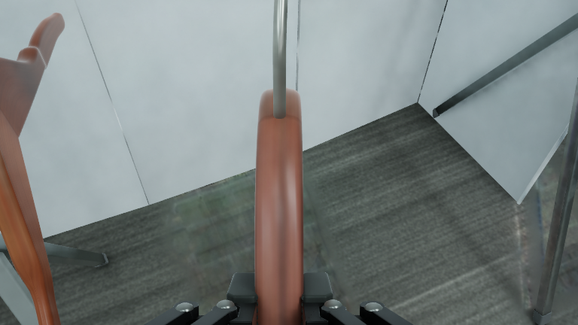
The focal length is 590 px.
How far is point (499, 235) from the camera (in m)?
1.510
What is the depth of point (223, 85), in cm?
130.7
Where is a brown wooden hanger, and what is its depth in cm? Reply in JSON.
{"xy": [285, 109], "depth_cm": 16.8}
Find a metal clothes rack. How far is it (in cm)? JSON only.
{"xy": [548, 296], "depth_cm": 131.9}
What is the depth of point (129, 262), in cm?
146.4
